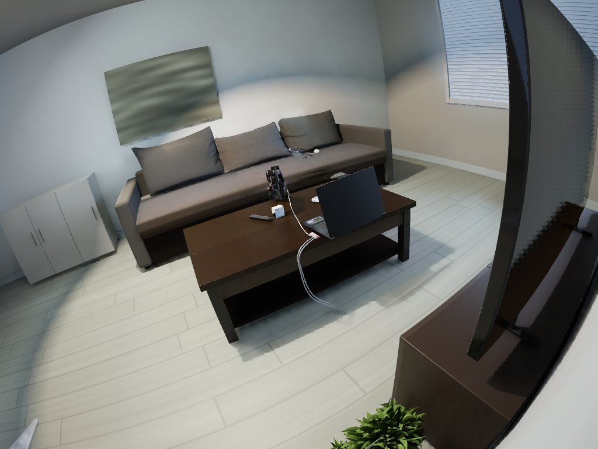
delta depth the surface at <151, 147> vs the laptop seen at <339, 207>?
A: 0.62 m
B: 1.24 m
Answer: B
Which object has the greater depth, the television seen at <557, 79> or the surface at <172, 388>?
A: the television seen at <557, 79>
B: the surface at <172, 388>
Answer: B
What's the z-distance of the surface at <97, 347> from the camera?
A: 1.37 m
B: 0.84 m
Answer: A
